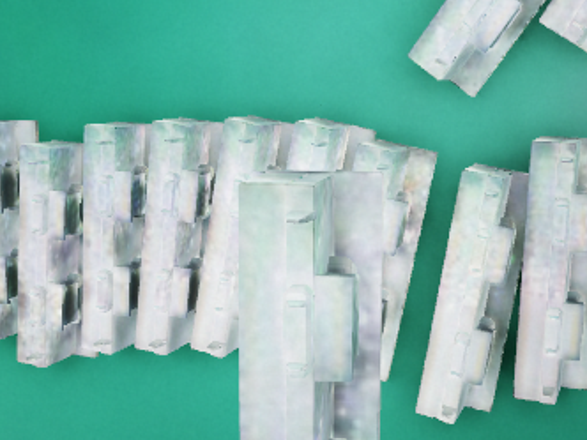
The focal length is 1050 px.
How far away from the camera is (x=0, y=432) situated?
18.01 inches

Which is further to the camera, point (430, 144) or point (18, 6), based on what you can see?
point (18, 6)

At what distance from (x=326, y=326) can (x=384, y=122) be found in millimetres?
208

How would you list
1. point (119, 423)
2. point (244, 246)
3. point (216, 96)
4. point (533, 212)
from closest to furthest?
point (244, 246) < point (533, 212) < point (216, 96) < point (119, 423)

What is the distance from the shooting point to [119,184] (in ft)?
1.290

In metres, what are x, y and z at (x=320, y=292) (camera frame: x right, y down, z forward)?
(0.005, 0.013, 0.184)

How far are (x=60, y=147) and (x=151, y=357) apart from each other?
0.093 metres

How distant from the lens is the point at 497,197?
347 mm

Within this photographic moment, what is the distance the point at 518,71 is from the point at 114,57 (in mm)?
158

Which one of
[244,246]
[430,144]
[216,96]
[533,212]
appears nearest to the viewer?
[244,246]

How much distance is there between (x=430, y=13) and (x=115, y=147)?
0.409 feet

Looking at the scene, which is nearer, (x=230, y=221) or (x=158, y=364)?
(x=230, y=221)

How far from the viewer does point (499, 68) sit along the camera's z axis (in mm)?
369

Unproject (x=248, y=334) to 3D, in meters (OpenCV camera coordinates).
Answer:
(-0.008, 0.021, 0.189)

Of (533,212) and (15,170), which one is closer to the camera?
(533,212)

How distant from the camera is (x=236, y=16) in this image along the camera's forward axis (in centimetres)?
39.8

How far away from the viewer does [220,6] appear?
400 millimetres

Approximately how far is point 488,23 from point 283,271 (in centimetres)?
18.4

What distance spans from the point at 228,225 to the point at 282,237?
0.197 metres

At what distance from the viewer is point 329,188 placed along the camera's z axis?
0.199m

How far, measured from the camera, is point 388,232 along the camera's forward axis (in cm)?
36.2

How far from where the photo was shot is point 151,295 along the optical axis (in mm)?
396

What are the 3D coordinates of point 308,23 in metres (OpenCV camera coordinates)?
(0.006, -0.072, 0.389)
